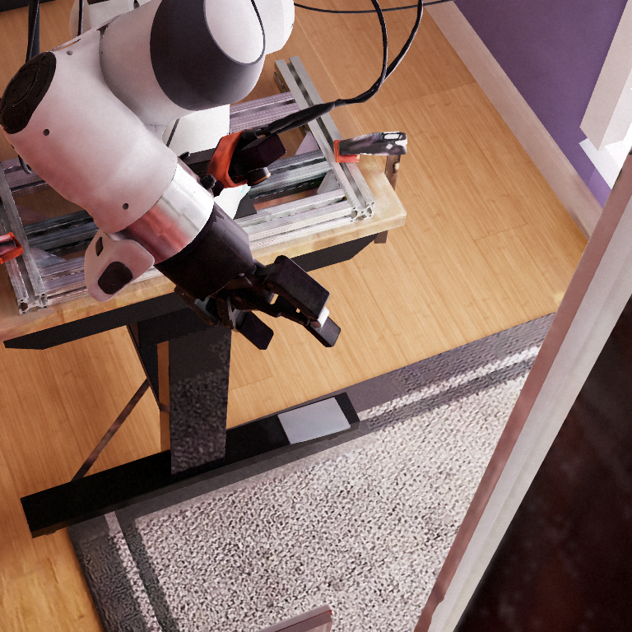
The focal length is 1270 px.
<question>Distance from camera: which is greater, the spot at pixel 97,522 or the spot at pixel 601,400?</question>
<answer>The spot at pixel 97,522.</answer>
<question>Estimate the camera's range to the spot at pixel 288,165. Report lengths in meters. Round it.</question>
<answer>1.8 m.</answer>
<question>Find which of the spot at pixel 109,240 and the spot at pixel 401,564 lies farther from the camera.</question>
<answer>The spot at pixel 401,564.</answer>
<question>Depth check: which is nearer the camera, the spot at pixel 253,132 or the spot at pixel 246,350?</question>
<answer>The spot at pixel 253,132.</answer>
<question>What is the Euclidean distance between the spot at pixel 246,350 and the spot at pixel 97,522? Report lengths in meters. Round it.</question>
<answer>0.5 m.</answer>
